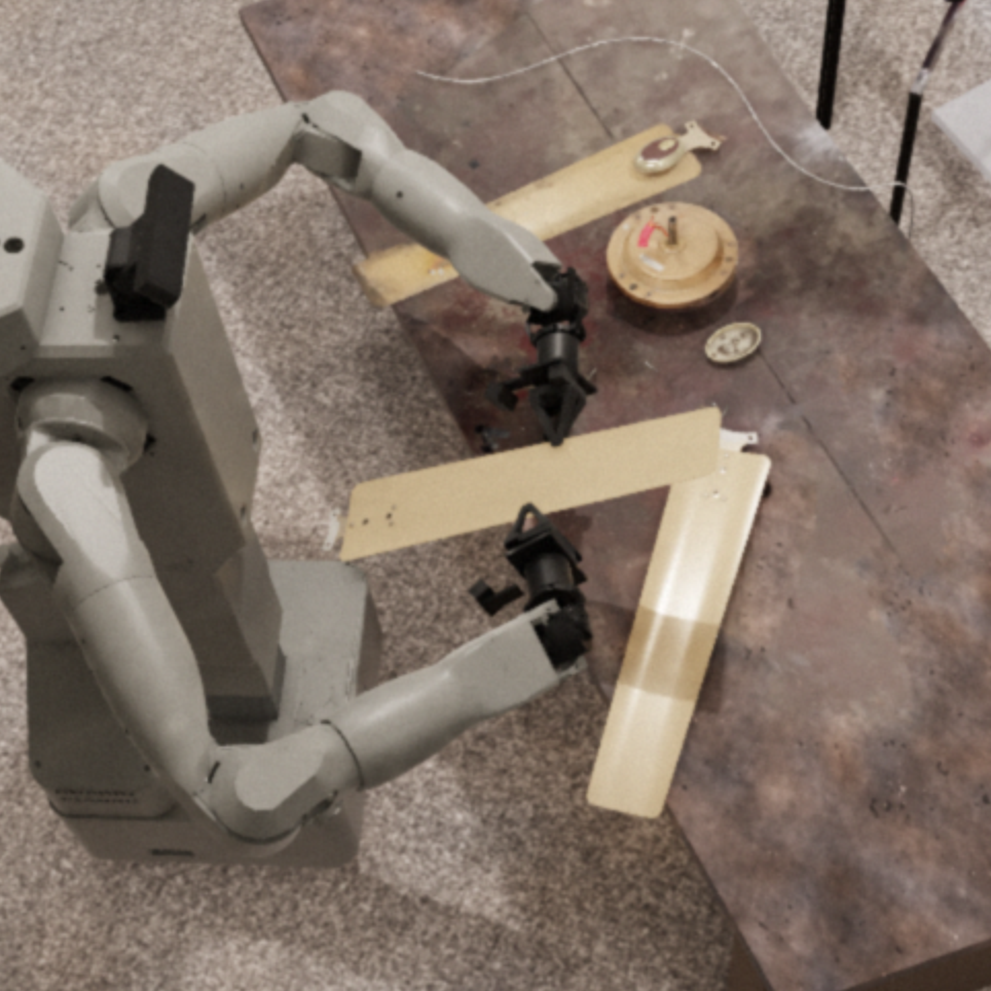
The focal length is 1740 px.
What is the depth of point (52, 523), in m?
1.98
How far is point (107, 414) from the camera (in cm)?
203.6
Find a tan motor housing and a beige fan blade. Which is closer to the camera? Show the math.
Tan motor housing: at (671, 241), depth ≈ 259.8 cm
Beige fan blade: at (634, 457), depth ≈ 222.0 cm
Depths: 222.0 < 259.8
Closer: beige fan blade
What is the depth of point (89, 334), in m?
2.00
